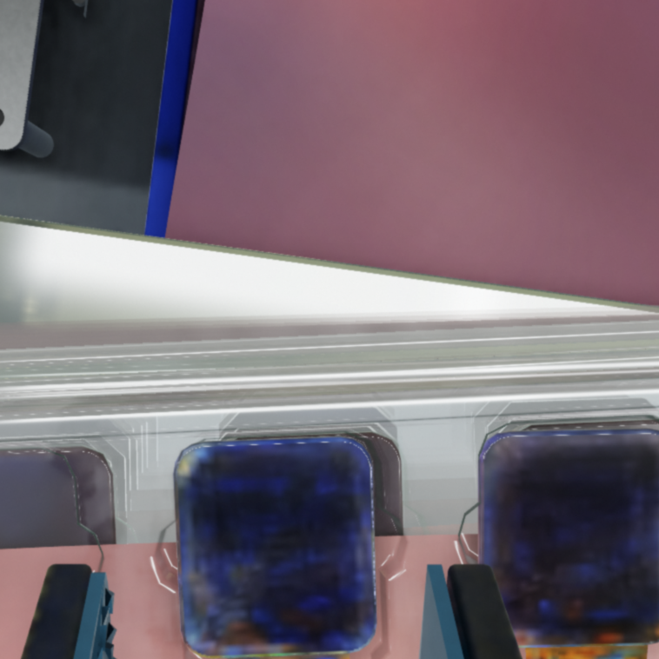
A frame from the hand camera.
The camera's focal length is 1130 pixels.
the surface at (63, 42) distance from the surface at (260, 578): 865 mm
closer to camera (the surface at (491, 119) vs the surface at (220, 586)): the surface at (220, 586)
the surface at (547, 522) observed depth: 196 mm
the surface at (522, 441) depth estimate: 195 mm
